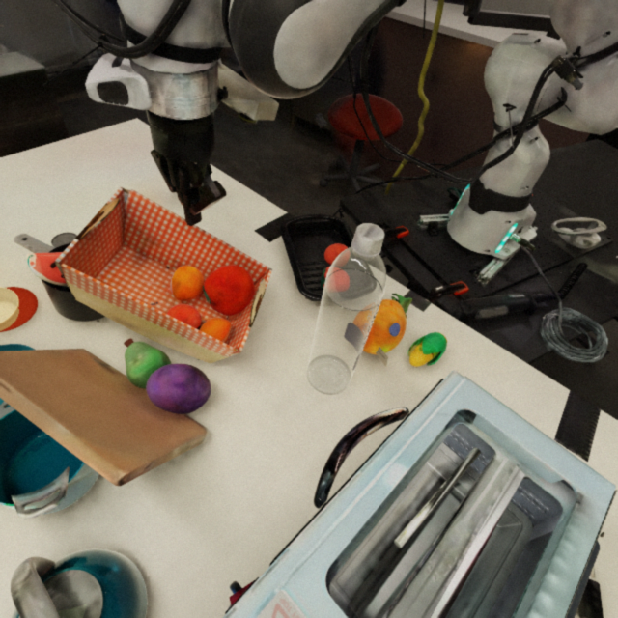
Operator: Tell me: the orange toy fruit at (182, 279) or the red swivel stool at (345, 121), which is nearer the camera?
Robot: the orange toy fruit
Operator: What's the z-distance of the clear water bottle at (351, 309) from the camera? Report lengths in inches.
Robot: approximately 17.8 inches
Operator: What's the as-the-crow-flies distance from the red swivel stool at (345, 121) to the light blue toaster oven at (338, 529)? Report lengths in inches.
Robot: approximately 78.7 inches
Operator: what is distance of the brown cardboard box at (136, 436) to the camera
Report lengths in inches.
Robot: approximately 17.6 inches
Operator: how far away is the clear water bottle at (351, 309) from the brown cardboard box at (136, 436)
Report lengths in inches.
Robot: approximately 11.3 inches
Operator: Need the closer of point (399, 321) and the light blue toaster oven at (338, 529) to the camera.
Robot: the light blue toaster oven at (338, 529)
Operator: What's the z-distance of point (457, 302) from the camera? Report lengths in inches.
Robot: approximately 32.9 inches
